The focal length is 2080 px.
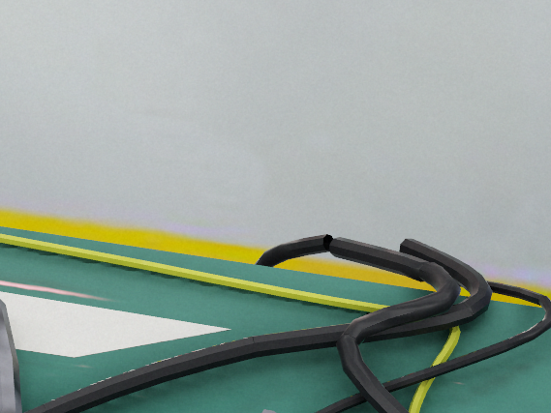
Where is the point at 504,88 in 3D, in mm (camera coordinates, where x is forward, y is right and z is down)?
(1642, 180, -93)

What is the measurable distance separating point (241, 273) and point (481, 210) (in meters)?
1.001

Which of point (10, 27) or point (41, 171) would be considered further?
point (10, 27)

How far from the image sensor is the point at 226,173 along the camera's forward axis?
1.595 metres

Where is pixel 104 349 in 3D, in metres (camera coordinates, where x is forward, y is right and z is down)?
(0.556, -0.046, 0.038)

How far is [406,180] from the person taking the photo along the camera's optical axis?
1.583m

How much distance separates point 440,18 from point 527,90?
4.16 inches

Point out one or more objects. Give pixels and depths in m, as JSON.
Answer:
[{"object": "black cord", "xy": [273, 257], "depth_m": 0.615}]

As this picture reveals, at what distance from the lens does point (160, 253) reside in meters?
0.578

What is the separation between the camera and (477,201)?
1.566 meters

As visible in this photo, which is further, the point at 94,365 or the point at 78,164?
the point at 78,164

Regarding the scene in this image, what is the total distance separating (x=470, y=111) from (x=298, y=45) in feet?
0.508

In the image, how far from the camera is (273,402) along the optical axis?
0.543 m

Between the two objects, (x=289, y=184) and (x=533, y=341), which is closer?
(x=533, y=341)

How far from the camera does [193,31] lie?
1699mm

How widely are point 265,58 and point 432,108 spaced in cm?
14.4

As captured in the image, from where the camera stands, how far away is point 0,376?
539mm

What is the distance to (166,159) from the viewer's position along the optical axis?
1.607 m
